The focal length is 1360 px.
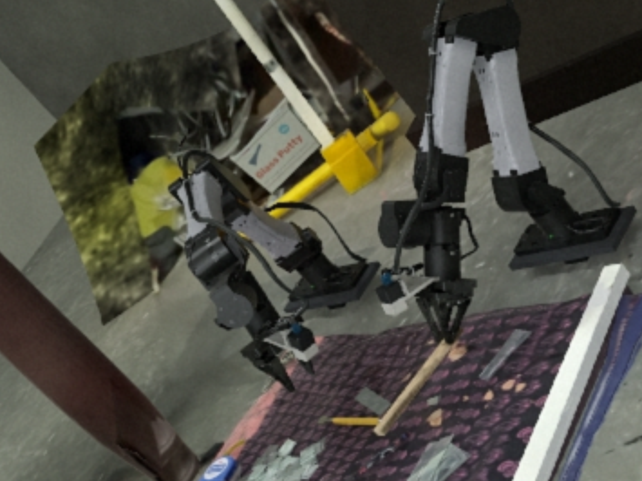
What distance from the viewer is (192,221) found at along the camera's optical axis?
7.319 feet

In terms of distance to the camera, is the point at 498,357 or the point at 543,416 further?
the point at 498,357

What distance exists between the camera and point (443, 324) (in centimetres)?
207.7

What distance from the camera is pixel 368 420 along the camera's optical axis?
7.200ft

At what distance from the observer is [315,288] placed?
266.3 cm

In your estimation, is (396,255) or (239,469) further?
(239,469)

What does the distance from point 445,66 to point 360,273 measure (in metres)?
0.647

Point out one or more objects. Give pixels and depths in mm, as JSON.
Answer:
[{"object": "long white bar", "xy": [586, 344], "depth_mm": 1929}, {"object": "blue tape measure", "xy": [216, 480], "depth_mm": 2342}, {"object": "wooden straightedge", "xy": [384, 429], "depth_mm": 2035}]

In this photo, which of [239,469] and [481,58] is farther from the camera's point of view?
[239,469]

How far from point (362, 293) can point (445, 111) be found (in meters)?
0.608

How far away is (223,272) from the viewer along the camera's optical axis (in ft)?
7.184

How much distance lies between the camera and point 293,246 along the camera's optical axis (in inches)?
101.25

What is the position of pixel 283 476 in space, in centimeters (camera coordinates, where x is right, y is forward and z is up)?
(-6.3, 224.9, -39.2)

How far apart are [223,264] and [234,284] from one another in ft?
0.179

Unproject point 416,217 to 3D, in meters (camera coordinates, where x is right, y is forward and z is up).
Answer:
(0.144, 2.037, 0.034)

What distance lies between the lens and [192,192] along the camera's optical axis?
2295 millimetres

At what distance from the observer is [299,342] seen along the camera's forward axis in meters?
2.100

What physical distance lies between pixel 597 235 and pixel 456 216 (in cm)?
24.0
